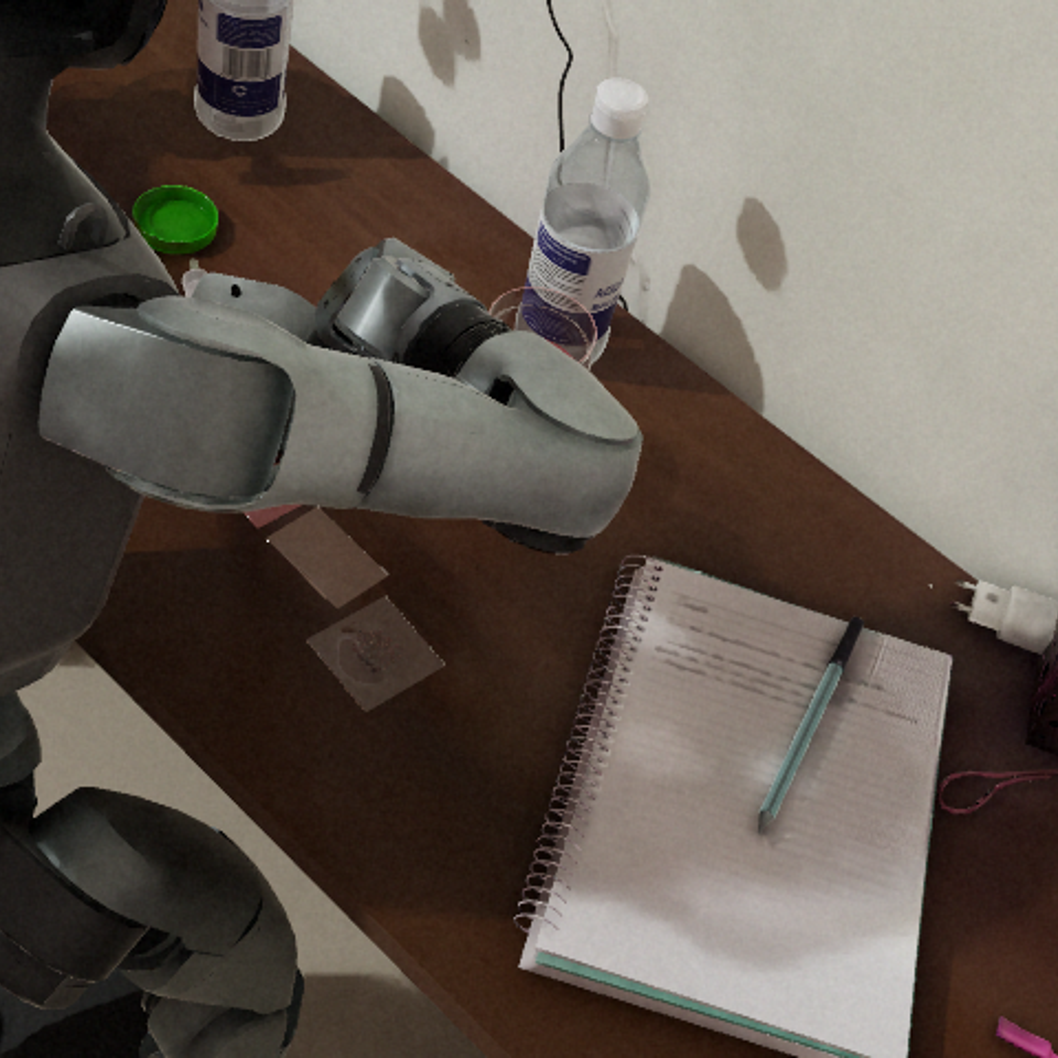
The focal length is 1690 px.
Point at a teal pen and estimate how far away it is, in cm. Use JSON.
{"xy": [779, 785], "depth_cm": 96.7}
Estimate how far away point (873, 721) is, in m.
1.02
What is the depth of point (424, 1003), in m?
1.66
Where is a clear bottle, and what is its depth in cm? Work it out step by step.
Location: (239, 89)
Edge pixels: (198, 67), (286, 71)
Size in pixels = √((286 - 198)² + (71 - 67)²) = 88 px
Real size ≈ 6.2 cm
Depth = focal length × real size / size in pixels = 1690 × 6.2 / 88 = 119.1 cm
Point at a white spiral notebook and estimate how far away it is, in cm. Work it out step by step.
Location: (679, 920)
Edge pixels: (566, 758), (927, 866)
Size in pixels = √((927 - 566)² + (866 - 758)²) = 377 px
Real size ≈ 21.6 cm
Depth = focal length × real size / size in pixels = 1690 × 21.6 / 377 = 96.8 cm
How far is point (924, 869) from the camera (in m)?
0.96
